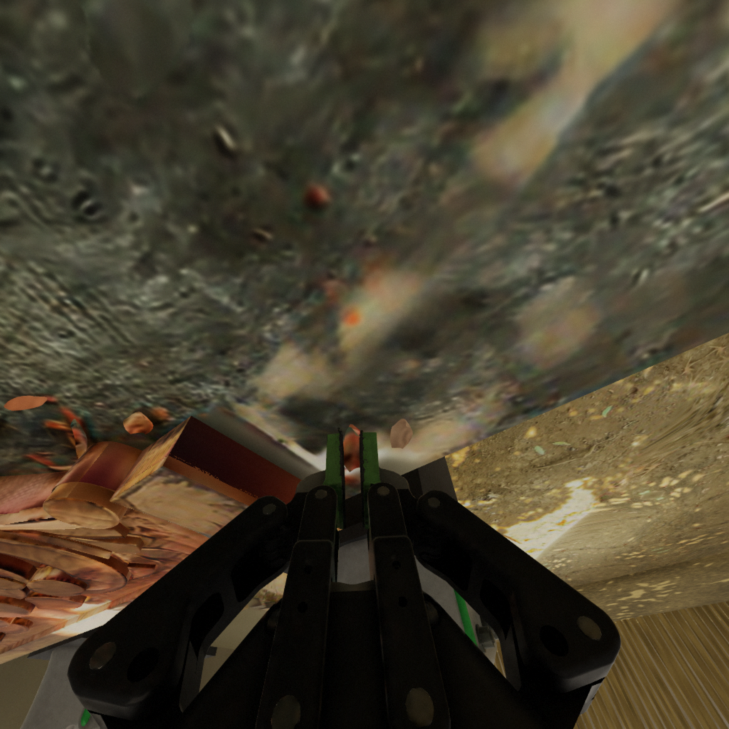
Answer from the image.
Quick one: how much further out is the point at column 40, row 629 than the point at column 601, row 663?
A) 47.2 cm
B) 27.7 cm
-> B) 27.7 cm
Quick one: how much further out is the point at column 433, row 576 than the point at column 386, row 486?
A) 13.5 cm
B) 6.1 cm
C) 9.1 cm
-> A) 13.5 cm
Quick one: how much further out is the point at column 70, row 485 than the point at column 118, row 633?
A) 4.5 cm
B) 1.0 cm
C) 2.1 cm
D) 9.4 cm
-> D) 9.4 cm
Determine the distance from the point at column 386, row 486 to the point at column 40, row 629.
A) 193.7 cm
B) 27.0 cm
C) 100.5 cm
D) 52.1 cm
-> D) 52.1 cm
